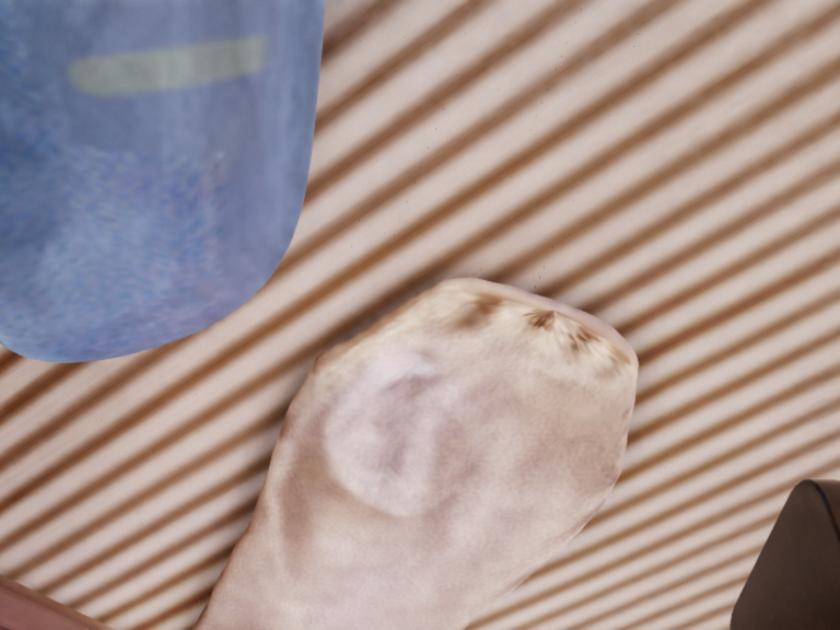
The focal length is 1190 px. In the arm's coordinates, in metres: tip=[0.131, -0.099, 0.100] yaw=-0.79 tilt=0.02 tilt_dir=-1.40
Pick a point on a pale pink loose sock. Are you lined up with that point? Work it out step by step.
Pale pink loose sock: pixel (527, 391)
Where the gripper would land: (194, 154)
Offset right in the picture ≈ 0.048 m
Offset up in the picture ≈ -0.070 m
Picture right, in the arm's axes = (cos(yaw), sin(yaw)) = (cos(-0.79), sin(-0.79)) = (0.704, -0.710)
Picture up, in the arm's axes = (-sin(yaw), cos(yaw)) = (0.710, 0.704)
Move = offset right × picture right + offset up × picture up = 0.048 × (0.704, -0.710) + (-0.070) × (0.710, 0.704) = (-0.016, -0.083) m
Goal = tip + move = (0.131, -0.099) + (-0.016, -0.083) = (0.115, -0.182) m
Distance to move = √((-0.016)² + (-0.083)²) = 0.085 m
Lined up (within 0.02 m)? 0.085 ≥ 0.02, so no
